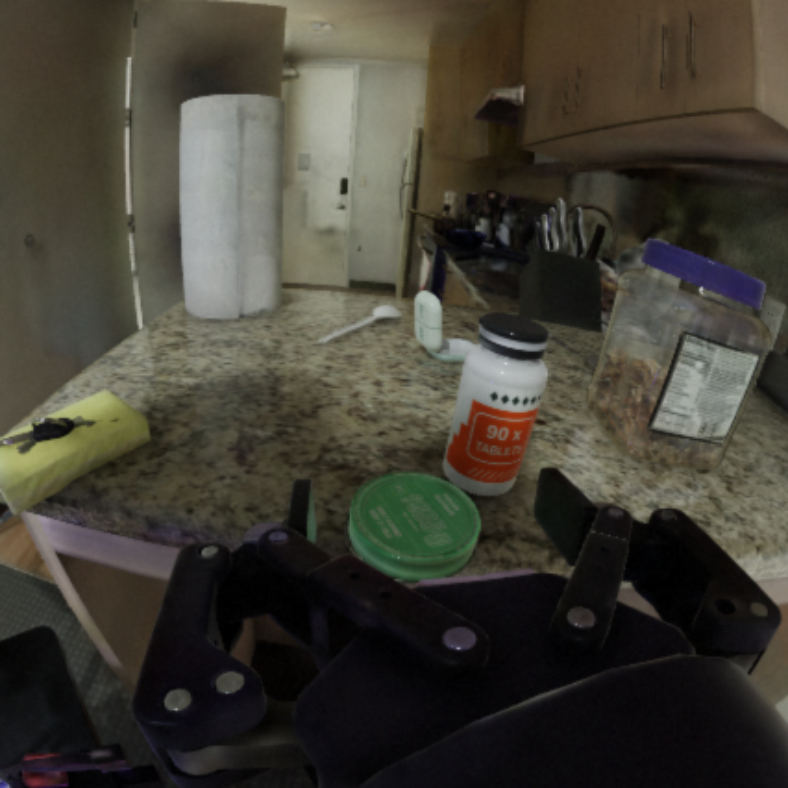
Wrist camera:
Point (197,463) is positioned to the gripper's left.
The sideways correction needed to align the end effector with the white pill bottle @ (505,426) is 6.0 cm to the right.
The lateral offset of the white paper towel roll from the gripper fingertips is 15.8 cm to the left.
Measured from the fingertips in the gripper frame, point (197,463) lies 12.6 cm to the left, 3.5 cm down and 10.3 cm forward.
